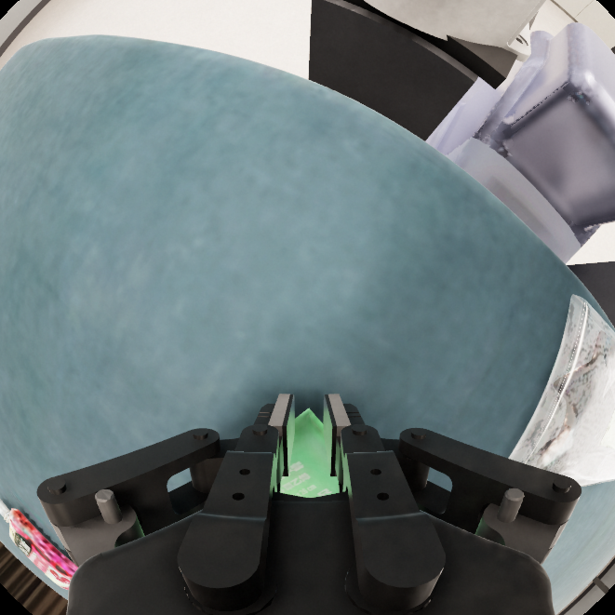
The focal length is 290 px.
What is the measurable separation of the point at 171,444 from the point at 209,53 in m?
0.212

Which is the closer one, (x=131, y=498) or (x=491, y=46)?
(x=131, y=498)

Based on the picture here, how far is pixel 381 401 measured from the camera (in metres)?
0.140

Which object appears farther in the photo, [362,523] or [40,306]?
[40,306]

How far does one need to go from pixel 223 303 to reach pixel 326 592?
0.124 meters

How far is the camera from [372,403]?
0.140 metres

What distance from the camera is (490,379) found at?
14.1cm

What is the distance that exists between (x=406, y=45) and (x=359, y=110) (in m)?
0.091

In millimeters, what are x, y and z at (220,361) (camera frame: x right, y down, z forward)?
(-43, 27, 137)

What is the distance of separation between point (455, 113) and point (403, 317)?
0.591 metres

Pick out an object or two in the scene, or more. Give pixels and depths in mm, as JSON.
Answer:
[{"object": "clear plastic bag", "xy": [565, 438], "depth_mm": 128}]

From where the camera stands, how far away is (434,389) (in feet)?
0.460

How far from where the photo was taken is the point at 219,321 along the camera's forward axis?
0.446 ft

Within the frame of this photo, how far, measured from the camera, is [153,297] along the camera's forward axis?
0.442 feet

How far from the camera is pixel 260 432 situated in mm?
83

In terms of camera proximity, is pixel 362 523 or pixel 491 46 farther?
pixel 491 46

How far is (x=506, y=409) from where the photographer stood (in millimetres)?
142

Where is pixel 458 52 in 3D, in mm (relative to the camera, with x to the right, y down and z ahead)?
(105, -177, 124)
